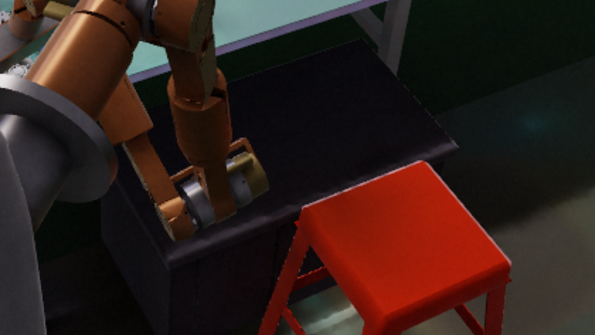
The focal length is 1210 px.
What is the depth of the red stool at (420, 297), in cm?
221.4
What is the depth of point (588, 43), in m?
3.197
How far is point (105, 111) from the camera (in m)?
1.530
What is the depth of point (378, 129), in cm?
244.2
